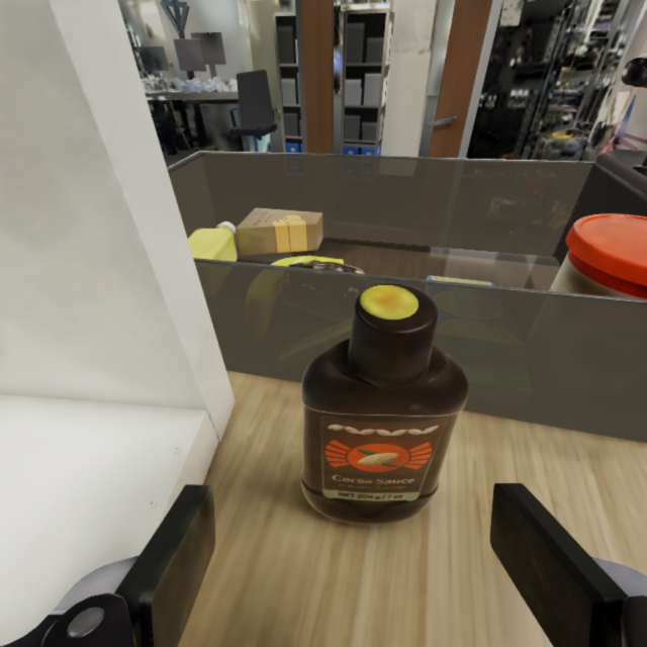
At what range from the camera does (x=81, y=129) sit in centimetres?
12.0

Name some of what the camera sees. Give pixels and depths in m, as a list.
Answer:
- dark brown sauce bottle [405, 450]: 0.154 m
- brown biscuit box [251, 241]: 0.448 m

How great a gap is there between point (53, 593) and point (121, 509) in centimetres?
3.9

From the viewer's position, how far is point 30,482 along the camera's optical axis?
0.624 ft

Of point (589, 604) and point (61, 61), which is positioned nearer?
point (589, 604)

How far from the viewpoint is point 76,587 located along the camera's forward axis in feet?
0.224

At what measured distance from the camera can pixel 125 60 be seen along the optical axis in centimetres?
13.0

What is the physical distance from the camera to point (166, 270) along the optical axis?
0.543ft

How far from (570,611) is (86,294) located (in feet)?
0.690

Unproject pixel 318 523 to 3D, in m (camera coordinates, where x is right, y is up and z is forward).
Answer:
(-0.003, -0.123, 0.208)

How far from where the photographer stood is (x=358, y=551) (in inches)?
7.73

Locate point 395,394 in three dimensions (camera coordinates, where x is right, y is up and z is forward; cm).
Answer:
(2.6, -2.6, 12.4)

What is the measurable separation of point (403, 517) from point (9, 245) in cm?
24.7

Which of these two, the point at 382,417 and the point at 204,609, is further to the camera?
the point at 204,609

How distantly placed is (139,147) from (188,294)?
0.075m

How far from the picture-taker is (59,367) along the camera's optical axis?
0.692ft

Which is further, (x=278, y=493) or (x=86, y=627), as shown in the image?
(x=278, y=493)

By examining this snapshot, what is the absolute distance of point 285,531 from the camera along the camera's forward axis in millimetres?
205
